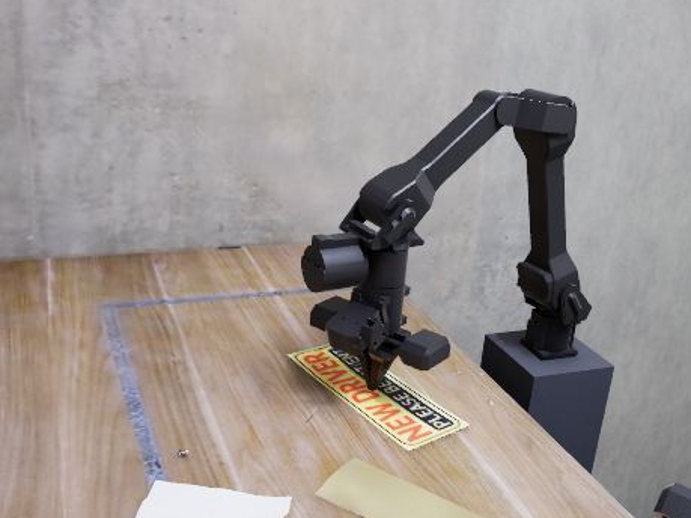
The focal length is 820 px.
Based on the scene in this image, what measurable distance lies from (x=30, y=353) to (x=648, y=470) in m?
1.694

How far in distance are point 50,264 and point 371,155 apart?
0.615 meters

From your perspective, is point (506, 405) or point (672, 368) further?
point (672, 368)

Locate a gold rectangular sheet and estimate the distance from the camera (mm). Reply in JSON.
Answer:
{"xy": [366, 487], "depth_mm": 873}

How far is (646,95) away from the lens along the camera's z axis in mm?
1765

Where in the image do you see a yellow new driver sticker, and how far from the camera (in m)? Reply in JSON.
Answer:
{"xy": [402, 417], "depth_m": 1.017}

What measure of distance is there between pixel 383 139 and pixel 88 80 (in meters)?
0.546

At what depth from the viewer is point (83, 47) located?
133.4cm

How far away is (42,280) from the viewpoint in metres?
1.334

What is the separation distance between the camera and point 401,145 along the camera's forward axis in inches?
62.77

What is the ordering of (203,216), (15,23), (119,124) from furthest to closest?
(203,216)
(119,124)
(15,23)

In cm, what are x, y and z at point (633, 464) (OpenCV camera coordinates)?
(76.2, 54.5, 214.7)

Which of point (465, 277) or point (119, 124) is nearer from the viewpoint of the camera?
point (119, 124)

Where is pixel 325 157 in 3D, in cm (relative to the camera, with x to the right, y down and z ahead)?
(-3.7, -19.2, 154.7)

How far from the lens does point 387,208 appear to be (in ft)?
3.109

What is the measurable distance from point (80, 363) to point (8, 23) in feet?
1.862

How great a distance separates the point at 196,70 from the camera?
1409 mm

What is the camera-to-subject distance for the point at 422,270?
5.602 ft

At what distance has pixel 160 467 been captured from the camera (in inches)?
35.02
